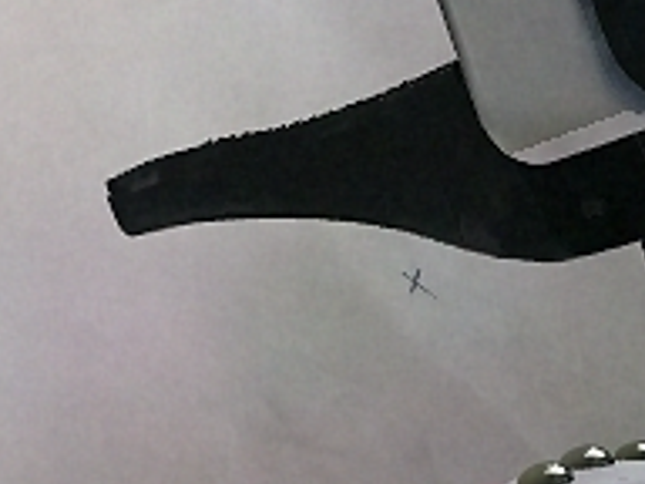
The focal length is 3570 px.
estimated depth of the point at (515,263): 78.0 cm
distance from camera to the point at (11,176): 70.5 cm
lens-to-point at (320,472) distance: 69.7 cm
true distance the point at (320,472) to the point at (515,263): 10.1 cm
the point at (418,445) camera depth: 71.9 cm
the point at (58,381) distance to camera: 67.2 cm
